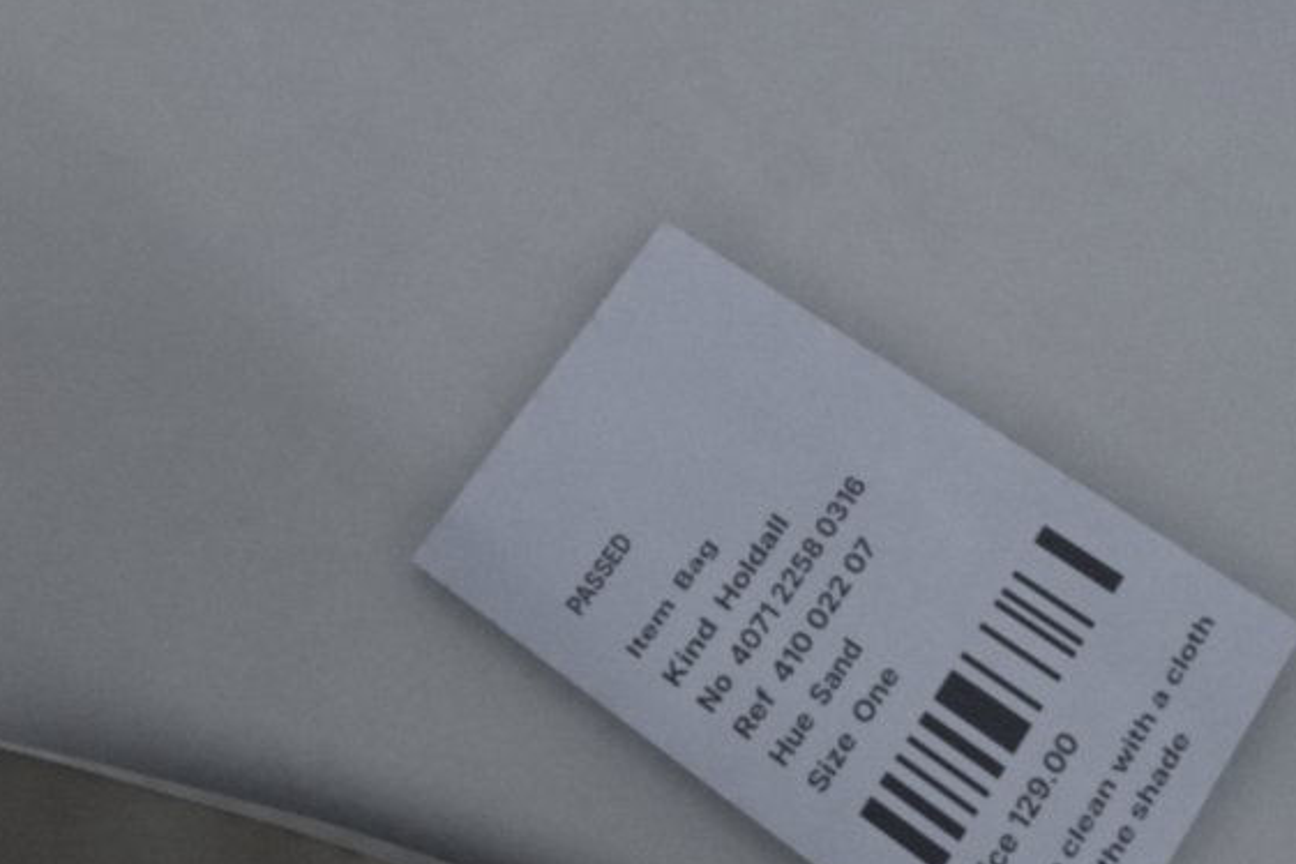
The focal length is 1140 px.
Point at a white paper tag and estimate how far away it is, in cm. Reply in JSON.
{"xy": [879, 662], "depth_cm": 13.3}
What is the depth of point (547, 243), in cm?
15.2
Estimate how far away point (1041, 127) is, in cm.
15.1
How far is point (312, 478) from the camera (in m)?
0.146
